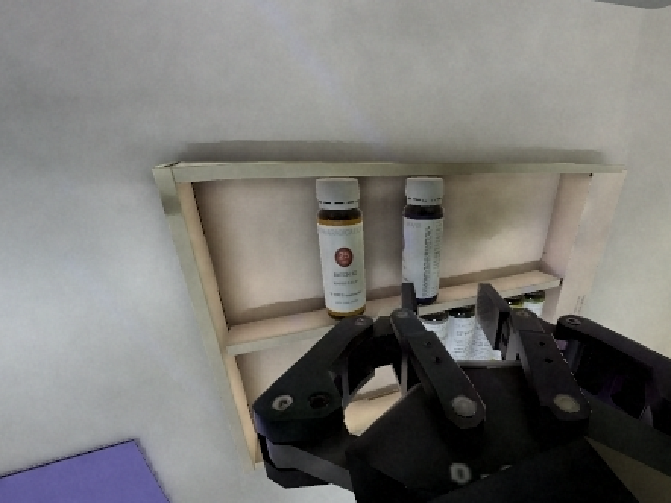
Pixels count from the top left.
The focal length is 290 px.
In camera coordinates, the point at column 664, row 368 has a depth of 6.5 cm.
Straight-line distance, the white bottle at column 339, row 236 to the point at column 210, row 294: 6.8 cm.
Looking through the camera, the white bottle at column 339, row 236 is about 15.3 cm away.
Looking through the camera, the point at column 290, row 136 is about 16.2 cm away.
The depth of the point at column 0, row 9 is 13.8 cm.
